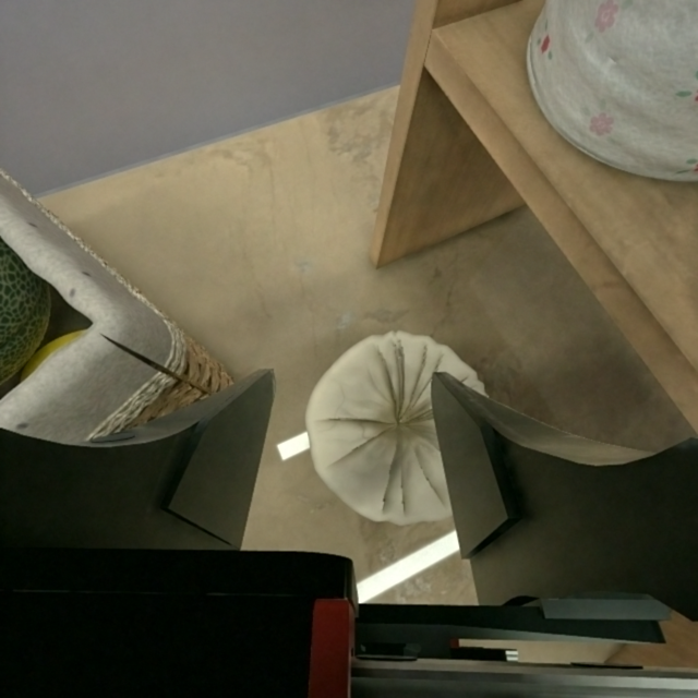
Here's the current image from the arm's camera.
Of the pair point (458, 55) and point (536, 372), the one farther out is point (536, 372).
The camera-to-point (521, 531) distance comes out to 0.072 meters.
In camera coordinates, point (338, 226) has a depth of 0.378 meters.
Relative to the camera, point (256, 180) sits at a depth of 0.390 meters.
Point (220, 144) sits 0.401 meters from the camera.
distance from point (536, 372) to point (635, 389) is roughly 0.094 meters
